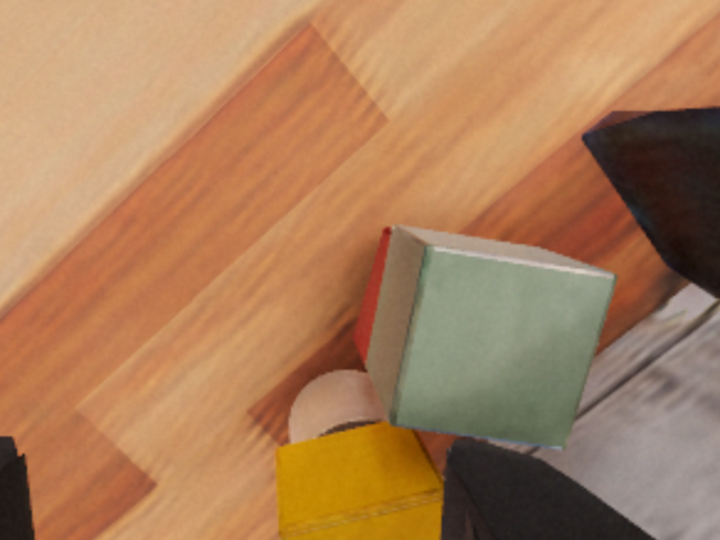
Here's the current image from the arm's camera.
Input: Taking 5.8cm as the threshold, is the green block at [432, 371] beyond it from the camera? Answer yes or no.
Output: Yes
